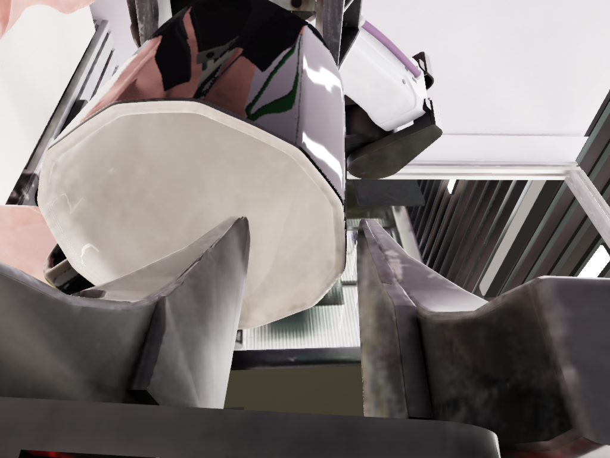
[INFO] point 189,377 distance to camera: 9.5 centimetres.
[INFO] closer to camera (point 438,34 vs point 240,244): Point 240,244.
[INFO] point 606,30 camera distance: 87.7 centimetres.
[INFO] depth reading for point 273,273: 17.1 centimetres.
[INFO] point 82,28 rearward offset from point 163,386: 60.2 centimetres.
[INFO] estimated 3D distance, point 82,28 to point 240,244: 67.2 centimetres.
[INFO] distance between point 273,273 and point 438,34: 81.3 centimetres.
